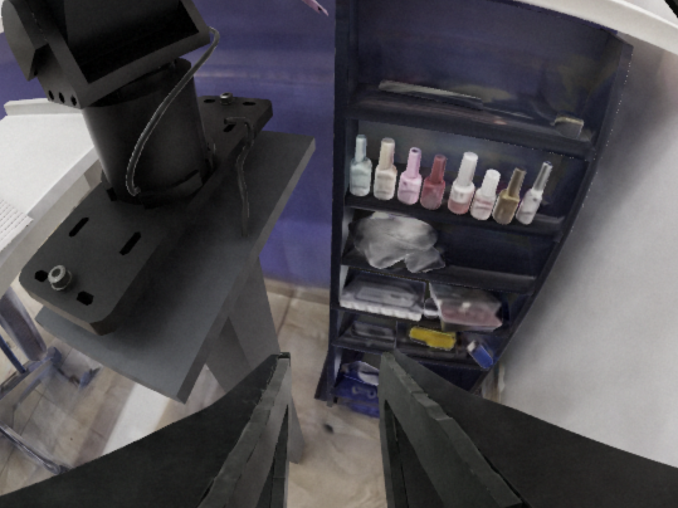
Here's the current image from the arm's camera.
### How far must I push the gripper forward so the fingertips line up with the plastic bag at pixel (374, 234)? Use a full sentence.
For the fingertips to be even with the plastic bag, the arm must advance 40 cm.

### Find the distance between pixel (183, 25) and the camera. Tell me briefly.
Pixel (183, 25) has a depth from the camera of 17 cm.

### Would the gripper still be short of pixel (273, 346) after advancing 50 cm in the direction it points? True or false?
False

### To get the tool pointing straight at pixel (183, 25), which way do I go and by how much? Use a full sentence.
For a straight-on approach to pixel (183, 25), shift the end effector 8 cm to the left and 11 cm up.

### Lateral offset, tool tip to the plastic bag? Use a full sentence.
The left/right displacement of the plastic bag relative to the tool tip is 7 cm to the right.

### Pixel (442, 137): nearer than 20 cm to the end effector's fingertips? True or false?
False

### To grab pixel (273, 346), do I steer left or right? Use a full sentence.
With the gripper as reference, pixel (273, 346) sits to the left.

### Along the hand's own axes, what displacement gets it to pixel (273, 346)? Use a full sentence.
It's 5 cm to the left, 16 cm down and 23 cm forward.

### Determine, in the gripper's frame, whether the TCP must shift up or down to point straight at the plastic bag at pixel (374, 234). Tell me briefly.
You'd move down.

